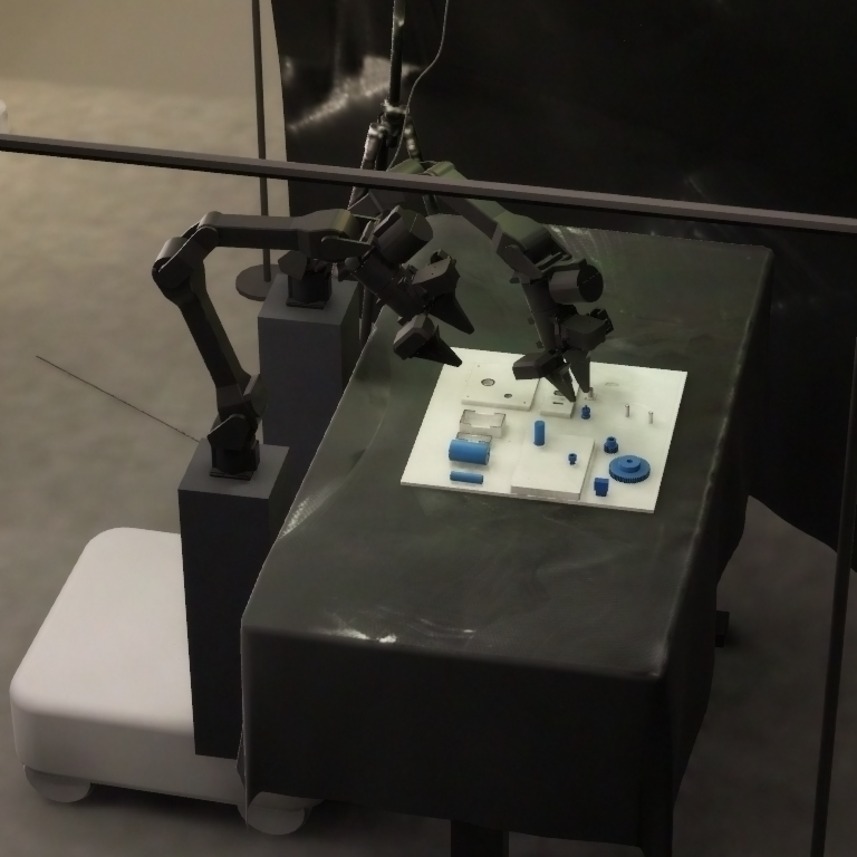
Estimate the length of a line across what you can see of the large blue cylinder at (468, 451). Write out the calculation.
Real span ≈ 6.3 cm
Endpoints: (448, 449), (489, 455)
Span in pixels = √((489 − 448)² + (455 − 449)²) = 41 px
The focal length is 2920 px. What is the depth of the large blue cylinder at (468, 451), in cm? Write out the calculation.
Distance = focal length × real span / span in pixels = 2920 × 6.3 / 41 = 448.7 cm
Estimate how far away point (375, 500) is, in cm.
436.1
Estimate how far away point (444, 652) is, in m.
4.06
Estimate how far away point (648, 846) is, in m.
4.16
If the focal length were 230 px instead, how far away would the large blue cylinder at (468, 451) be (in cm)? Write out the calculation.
Distance = focal length × real span / span in pixels = 230 × 6.3 / 41 = 35.3 cm
